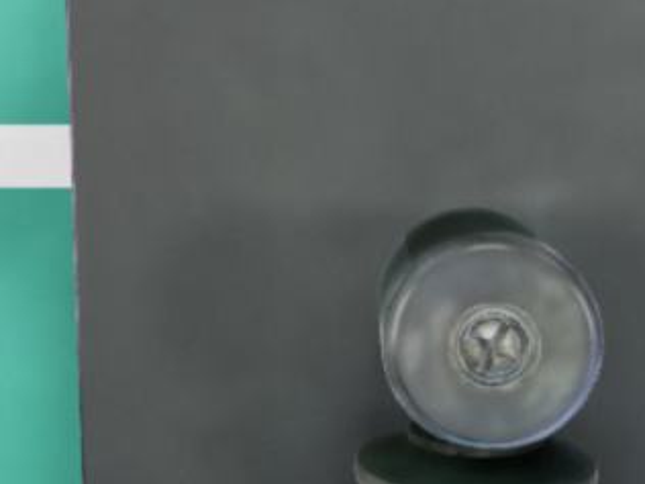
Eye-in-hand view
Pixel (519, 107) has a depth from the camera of 7.6 inches.
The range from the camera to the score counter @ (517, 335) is 6.5 inches.
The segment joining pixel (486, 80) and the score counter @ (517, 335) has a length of 1.7 inches.
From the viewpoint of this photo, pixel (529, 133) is 7.6 inches away.
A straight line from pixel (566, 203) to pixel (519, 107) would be 0.6 inches long.
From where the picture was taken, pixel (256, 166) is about 7.7 inches away.
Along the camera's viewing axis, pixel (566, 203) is 7.7 inches out.
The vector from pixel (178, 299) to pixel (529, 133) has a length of 2.2 inches.
